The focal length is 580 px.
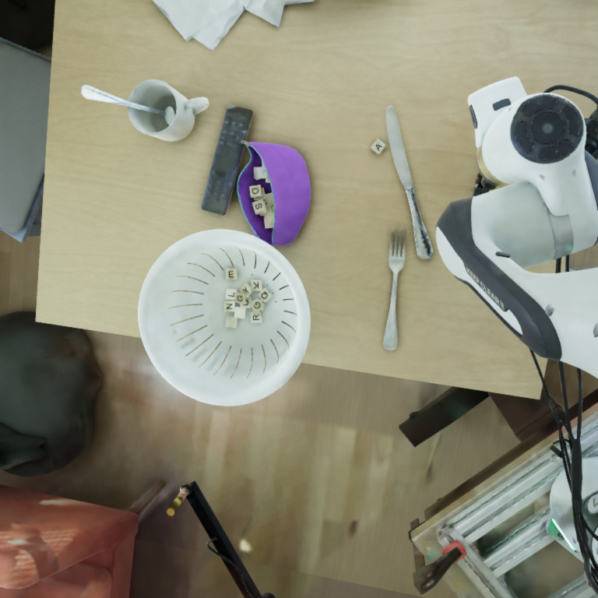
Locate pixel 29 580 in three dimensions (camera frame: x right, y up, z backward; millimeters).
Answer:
(-599, -625, -1286)

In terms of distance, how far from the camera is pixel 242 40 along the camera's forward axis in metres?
0.96

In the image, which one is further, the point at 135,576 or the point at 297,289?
the point at 135,576

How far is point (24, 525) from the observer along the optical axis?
1453mm

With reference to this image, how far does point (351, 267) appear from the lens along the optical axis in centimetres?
98.0

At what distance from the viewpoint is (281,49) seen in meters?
0.95

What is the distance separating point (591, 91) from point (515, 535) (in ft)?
2.41

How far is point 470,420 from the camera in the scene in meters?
1.76

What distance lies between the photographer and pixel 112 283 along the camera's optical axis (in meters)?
1.04

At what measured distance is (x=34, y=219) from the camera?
144.0cm

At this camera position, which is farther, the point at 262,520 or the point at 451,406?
the point at 262,520

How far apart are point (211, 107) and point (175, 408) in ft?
3.81

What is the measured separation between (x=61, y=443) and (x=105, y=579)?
446 millimetres

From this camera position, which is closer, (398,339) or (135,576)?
(398,339)

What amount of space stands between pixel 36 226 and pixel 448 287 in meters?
1.04

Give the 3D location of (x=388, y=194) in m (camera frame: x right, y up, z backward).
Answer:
(0.147, 0.173, -0.957)

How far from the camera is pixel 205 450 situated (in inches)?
74.47

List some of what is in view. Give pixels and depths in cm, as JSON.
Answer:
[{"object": "purple pouch", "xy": [288, 171], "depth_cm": 93.8}, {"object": "butter knife", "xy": [402, 167], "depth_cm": 94.5}, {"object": "white colander", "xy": [211, 385], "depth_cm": 90.0}, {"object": "silver fork", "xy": [392, 337], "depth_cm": 98.0}, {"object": "silver utensil", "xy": [103, 96], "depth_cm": 85.9}, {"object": "black remote", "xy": [230, 134], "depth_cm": 96.0}]
